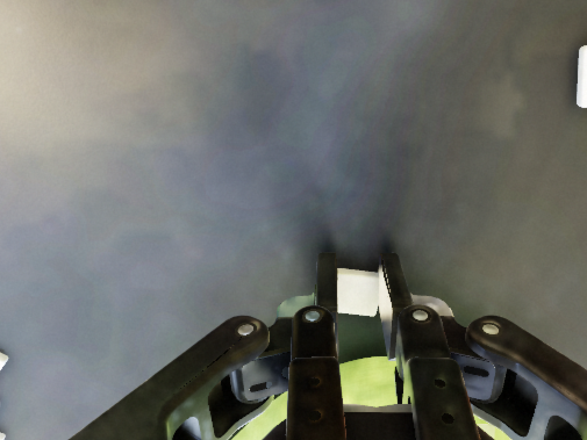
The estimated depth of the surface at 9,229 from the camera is 17.5 cm.
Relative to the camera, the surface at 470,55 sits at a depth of 13.8 cm.
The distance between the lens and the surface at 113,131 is 15.7 cm.
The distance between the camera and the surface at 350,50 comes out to 14.0 cm.
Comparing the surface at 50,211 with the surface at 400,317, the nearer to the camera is the surface at 400,317.
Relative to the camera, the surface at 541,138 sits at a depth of 14.6 cm.
